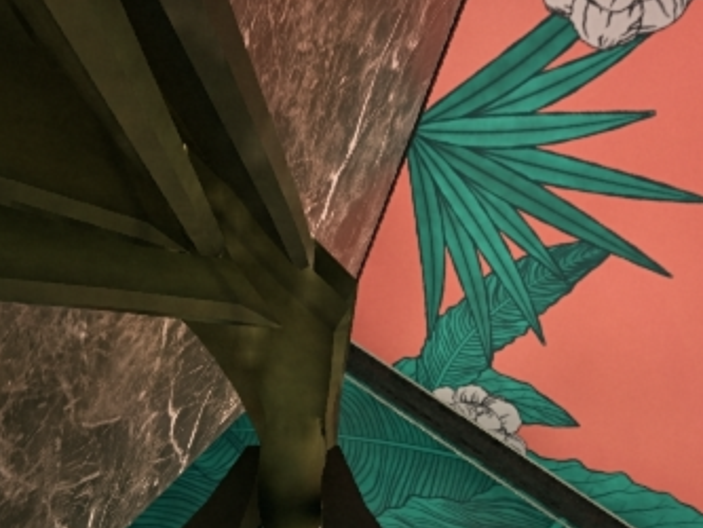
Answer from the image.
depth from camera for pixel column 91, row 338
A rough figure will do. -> 35 cm
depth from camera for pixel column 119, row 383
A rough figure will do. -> 40 cm
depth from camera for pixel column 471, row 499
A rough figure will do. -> 76 cm
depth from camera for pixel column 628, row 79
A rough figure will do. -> 54 cm
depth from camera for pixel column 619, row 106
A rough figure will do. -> 55 cm
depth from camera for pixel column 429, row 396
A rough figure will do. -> 81 cm
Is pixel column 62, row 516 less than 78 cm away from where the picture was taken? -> yes
